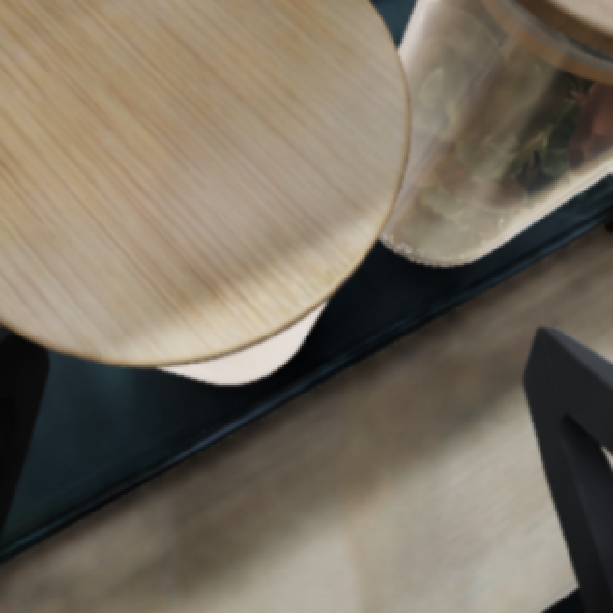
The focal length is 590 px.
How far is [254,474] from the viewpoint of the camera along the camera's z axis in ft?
0.773

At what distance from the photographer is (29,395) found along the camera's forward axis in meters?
0.108

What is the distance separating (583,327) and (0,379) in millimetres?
222

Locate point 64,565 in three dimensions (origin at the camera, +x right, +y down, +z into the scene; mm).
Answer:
(-87, 89, 227)

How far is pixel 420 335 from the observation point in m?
0.247

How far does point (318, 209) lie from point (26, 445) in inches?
2.82

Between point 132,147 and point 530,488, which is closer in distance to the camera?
point 132,147

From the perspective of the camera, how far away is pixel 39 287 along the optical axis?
7.1cm

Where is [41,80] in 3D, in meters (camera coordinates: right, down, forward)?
(-0.037, -0.031, 0.074)

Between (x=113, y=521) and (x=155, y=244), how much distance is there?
186 mm

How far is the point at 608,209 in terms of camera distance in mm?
241

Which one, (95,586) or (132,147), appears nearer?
(132,147)

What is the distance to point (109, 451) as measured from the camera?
22.1 cm

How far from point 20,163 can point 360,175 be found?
0.045 m

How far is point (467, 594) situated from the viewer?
0.236m

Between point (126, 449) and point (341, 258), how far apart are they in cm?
17.3

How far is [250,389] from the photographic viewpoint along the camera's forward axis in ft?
0.744

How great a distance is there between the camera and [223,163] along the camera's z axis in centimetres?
7.4

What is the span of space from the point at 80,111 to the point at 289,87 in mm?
29

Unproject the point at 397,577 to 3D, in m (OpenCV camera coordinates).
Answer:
(0.030, 0.090, 0.235)
